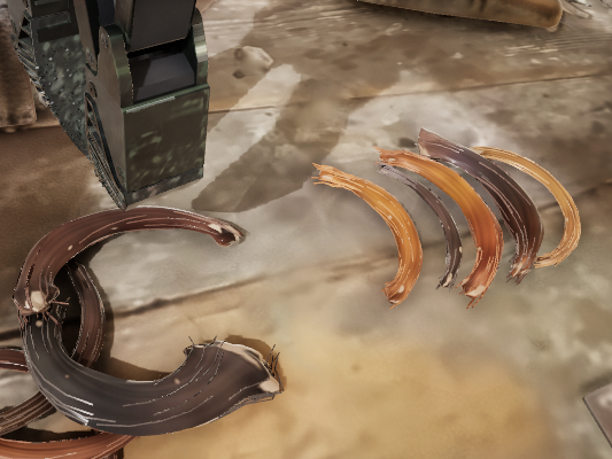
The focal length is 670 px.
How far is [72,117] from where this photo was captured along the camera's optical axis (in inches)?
9.75

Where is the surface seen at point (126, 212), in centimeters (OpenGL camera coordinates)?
(-7.9, 0.7, -29.4)

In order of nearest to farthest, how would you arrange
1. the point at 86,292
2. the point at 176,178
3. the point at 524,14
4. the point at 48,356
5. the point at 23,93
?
the point at 176,178, the point at 48,356, the point at 86,292, the point at 23,93, the point at 524,14

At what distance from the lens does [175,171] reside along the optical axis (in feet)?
0.68

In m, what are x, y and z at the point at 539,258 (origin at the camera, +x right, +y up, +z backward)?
(0.114, -0.014, -0.331)

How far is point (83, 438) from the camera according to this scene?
0.23m

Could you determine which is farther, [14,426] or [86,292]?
[86,292]

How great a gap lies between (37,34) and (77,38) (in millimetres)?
14

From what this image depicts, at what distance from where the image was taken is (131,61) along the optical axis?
183 mm

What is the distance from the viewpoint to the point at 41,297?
0.24 meters

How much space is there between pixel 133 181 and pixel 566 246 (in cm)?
22.9

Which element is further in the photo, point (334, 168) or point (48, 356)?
point (334, 168)

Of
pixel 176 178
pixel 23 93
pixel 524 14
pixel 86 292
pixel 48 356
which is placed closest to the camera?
pixel 176 178

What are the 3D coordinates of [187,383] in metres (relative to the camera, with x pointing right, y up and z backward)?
(-0.042, -0.055, -0.240)

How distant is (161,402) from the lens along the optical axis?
23.3cm

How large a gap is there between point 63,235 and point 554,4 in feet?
1.19

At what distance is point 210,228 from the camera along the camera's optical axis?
0.976 ft

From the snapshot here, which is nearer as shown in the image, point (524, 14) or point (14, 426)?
point (14, 426)

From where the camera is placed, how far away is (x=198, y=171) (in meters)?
0.21

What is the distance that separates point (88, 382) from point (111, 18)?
124 millimetres

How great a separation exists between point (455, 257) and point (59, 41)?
0.641 ft

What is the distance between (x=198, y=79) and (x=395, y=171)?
17.9cm

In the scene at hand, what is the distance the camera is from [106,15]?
0.18 m
